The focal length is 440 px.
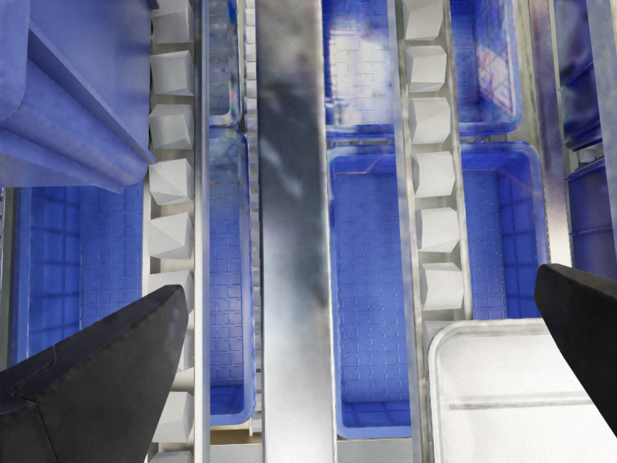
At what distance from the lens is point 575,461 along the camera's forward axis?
0.866 ft

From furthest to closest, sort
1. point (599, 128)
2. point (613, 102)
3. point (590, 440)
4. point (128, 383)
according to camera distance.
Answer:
point (599, 128), point (613, 102), point (590, 440), point (128, 383)

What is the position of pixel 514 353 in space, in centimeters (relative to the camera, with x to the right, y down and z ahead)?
(12.6, 7.5, 27.1)

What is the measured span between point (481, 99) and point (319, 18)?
26.90 inches

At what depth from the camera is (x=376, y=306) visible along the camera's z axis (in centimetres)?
82.6

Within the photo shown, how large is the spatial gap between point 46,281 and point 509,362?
28.05 inches

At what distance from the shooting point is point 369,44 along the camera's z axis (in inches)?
34.59

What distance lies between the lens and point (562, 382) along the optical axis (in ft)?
0.884

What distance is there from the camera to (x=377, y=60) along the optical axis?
875 mm

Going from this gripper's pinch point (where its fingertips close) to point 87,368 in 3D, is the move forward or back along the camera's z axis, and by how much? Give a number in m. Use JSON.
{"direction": "back", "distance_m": 0.041}

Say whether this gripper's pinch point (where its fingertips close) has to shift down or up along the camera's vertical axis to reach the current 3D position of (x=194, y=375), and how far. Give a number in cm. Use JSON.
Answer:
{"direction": "down", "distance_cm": 7.5}

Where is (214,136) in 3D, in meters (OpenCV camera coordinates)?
(-0.151, -0.152, 0.709)

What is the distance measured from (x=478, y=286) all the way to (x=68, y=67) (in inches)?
31.67

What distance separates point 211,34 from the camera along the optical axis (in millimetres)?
874

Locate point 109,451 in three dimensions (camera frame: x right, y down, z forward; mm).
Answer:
(-34, 38, 76)

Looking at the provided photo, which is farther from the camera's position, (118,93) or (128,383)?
(118,93)

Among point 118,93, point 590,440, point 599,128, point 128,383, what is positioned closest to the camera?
point 128,383

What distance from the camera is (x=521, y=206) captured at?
77.7 cm

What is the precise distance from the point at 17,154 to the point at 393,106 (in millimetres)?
240

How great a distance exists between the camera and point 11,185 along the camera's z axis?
274mm

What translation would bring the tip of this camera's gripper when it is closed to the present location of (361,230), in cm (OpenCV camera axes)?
(8.9, -1.7, 73.0)

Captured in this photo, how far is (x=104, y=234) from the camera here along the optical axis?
2.722 feet

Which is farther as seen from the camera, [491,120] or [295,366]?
[491,120]

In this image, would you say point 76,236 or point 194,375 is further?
point 76,236

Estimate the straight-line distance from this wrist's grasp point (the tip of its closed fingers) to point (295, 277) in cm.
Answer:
14.9

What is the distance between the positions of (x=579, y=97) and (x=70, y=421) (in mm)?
961

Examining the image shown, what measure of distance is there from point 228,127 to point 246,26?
301mm
